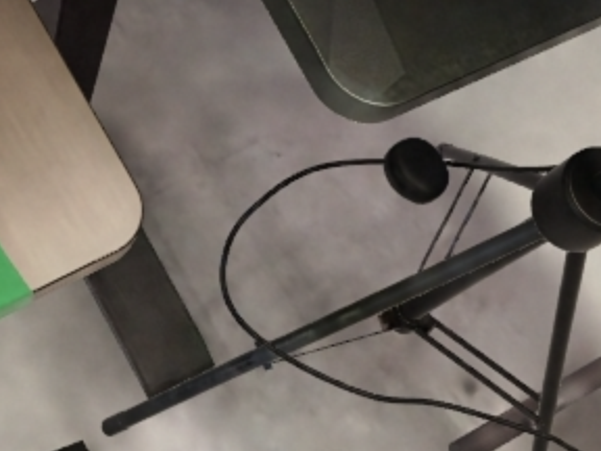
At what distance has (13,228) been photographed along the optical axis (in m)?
0.37

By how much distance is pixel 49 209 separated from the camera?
375 millimetres

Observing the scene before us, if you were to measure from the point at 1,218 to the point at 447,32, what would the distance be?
16.5 cm

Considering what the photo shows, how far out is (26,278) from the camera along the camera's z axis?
366mm

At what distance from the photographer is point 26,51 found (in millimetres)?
391

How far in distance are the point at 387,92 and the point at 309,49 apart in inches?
1.17

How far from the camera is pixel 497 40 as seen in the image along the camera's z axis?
1.341ft

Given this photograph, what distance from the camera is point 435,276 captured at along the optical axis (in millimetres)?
827

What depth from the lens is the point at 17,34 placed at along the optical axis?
392 mm

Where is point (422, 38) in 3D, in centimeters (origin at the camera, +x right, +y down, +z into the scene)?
(4.2, -6.4, 39.9)

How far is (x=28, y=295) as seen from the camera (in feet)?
1.20

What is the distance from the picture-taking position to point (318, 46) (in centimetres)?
38.6

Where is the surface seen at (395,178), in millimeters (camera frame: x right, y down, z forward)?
(79, -39, 960)

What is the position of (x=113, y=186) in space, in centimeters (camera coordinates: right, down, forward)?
(-6.3, -1.3, 38.5)
